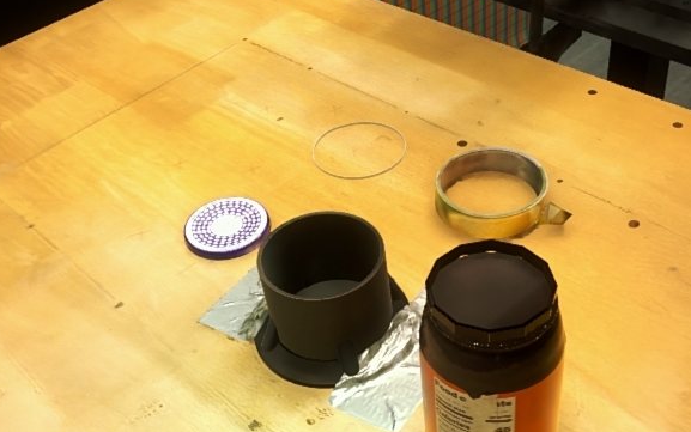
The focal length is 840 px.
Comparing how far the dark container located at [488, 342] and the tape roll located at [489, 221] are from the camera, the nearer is the dark container.
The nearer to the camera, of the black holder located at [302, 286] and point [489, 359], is point [489, 359].
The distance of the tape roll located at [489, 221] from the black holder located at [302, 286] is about 139 millimetres.
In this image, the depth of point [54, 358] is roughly 560 millimetres.
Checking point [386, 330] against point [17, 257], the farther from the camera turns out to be point [17, 257].
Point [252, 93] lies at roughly 791 millimetres from the camera.
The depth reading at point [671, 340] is 517 millimetres.
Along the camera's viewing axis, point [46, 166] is 734 millimetres out.
